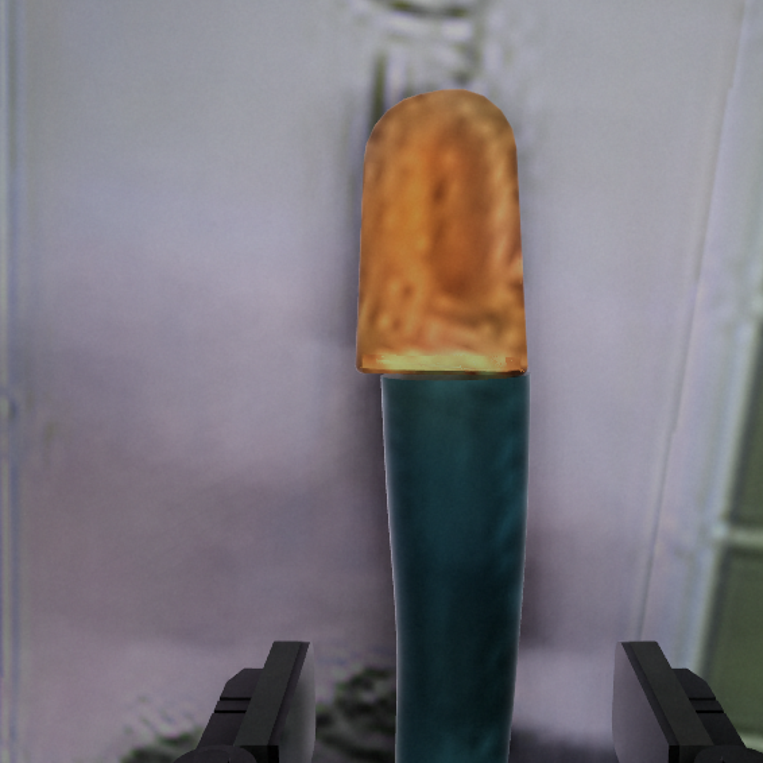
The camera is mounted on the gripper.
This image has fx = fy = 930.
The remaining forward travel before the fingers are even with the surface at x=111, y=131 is 31 mm.
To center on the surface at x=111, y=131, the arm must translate left.
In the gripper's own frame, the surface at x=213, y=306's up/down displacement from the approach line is 68 mm up.
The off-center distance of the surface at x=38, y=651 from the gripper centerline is 92 mm left.
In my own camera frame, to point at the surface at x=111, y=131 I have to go up.
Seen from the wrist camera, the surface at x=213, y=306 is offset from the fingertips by 50 mm left.
